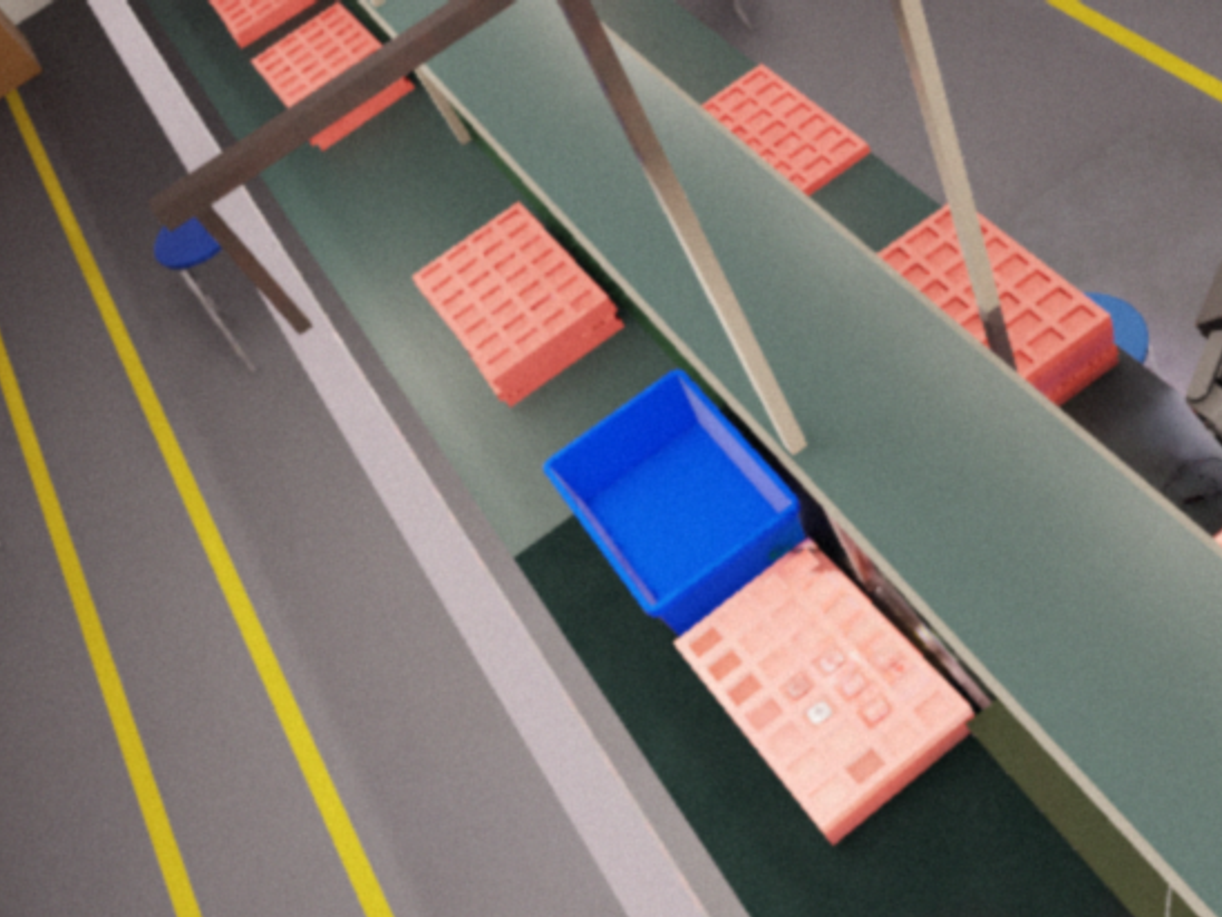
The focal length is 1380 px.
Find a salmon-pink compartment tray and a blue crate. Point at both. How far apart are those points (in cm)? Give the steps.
Salmon-pink compartment tray: at (768, 636), depth ≈ 257.3 cm
Blue crate: at (658, 454), depth ≈ 298.8 cm
Gap in the image plane ≈ 44.4 cm
Depth gap = 298.8 - 257.3 = 41.5 cm
Distance = √(gap in the image plane² + depth gap²) = √(44.4² + 41.5²) = 60.8 cm
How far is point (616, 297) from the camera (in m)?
3.32
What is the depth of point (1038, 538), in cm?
204.7
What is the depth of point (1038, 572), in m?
2.02
